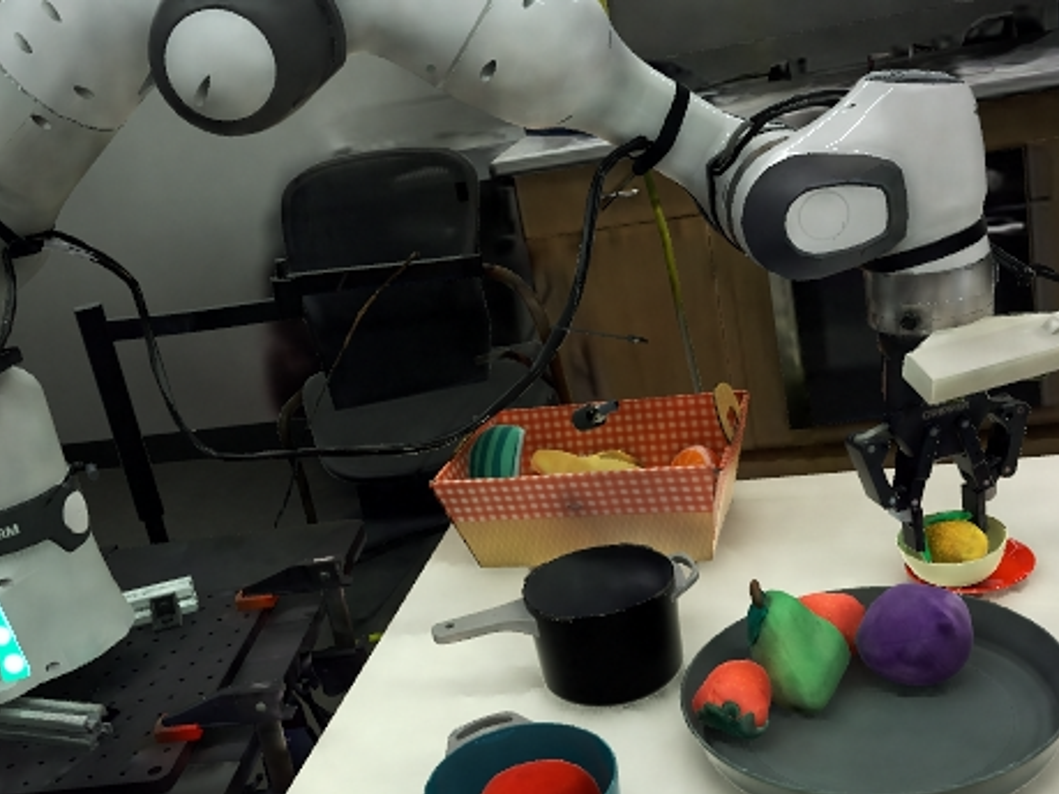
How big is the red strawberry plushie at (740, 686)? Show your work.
Physical size: about 5.0 cm
Edges: (723, 731), (750, 660)
Apparent size = sqrt((750 - 723)^2 + (731 - 660)^2) = 76 px
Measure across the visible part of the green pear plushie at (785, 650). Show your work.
Physical size: about 6.9 cm
Edges: (745, 630), (840, 678)
Apparent size = sqrt((840 - 745)^2 + (678 - 630)^2) = 106 px
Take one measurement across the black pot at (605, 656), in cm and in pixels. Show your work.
Physical size: about 11.3 cm
Edges: (549, 692), (573, 551)
Apparent size = sqrt((573 - 549)^2 + (692 - 551)^2) = 143 px
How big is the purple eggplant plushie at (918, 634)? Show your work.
Physical size: about 7.1 cm
Edges: (860, 623), (970, 645)
Apparent size = sqrt((970 - 860)^2 + (645 - 623)^2) = 112 px
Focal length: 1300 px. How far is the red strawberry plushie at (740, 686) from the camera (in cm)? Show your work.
Distance = focal length * physical size / apparent size = 1300 * 5.0 / 76 = 85.5 cm
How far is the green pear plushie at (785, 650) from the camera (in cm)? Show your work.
Distance = focal length * physical size / apparent size = 1300 * 6.9 / 106 = 84.6 cm
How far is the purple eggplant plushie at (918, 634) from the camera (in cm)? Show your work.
Distance = focal length * physical size / apparent size = 1300 * 7.1 / 112 = 82.4 cm
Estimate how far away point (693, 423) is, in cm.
124.6
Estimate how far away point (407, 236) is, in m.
2.695
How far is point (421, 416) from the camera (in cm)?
266.5
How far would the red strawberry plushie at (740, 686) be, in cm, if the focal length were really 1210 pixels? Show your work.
Distance = focal length * physical size / apparent size = 1210 * 5.0 / 76 = 79.6 cm
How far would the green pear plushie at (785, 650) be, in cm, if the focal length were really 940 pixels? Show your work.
Distance = focal length * physical size / apparent size = 940 * 6.9 / 106 = 61.2 cm
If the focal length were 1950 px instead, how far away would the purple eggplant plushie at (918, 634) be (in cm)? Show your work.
Distance = focal length * physical size / apparent size = 1950 * 7.1 / 112 = 123.6 cm
